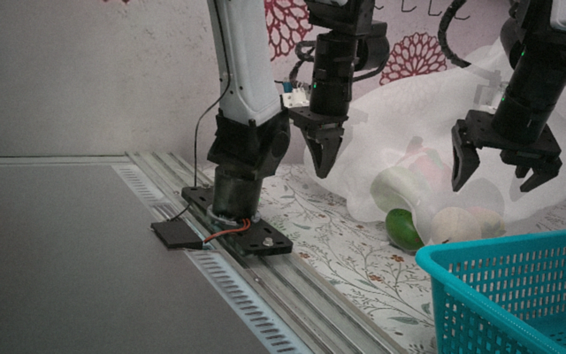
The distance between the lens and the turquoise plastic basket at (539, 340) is 0.513 m.
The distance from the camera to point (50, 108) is 1.017 m.
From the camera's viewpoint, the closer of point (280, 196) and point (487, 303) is point (487, 303).
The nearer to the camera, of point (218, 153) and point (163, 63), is point (218, 153).
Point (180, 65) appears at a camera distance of 1.097 m.
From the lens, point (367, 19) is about 0.890 m away.
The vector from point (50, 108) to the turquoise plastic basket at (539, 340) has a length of 0.778 m.
